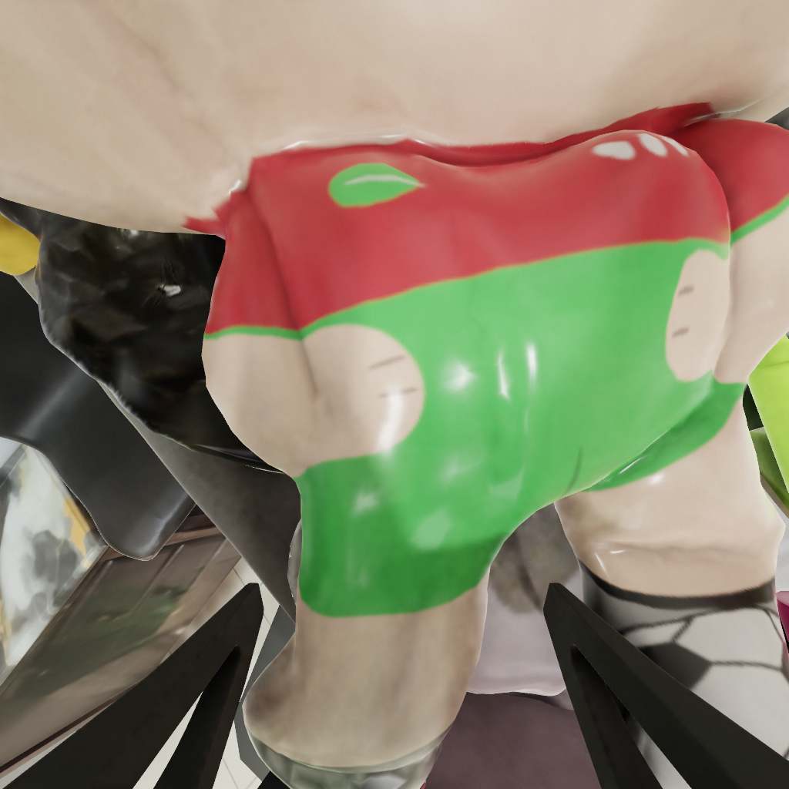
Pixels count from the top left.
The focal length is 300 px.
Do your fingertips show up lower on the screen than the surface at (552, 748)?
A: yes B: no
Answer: B: no
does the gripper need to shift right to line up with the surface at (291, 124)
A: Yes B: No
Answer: B: No
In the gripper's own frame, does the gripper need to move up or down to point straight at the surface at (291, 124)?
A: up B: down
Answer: A: up
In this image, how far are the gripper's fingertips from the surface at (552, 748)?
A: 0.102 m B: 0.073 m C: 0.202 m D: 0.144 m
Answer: D: 0.144 m
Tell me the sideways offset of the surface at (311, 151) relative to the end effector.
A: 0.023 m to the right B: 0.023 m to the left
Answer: B: 0.023 m to the left
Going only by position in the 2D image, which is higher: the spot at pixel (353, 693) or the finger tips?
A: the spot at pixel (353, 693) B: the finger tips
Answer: B: the finger tips
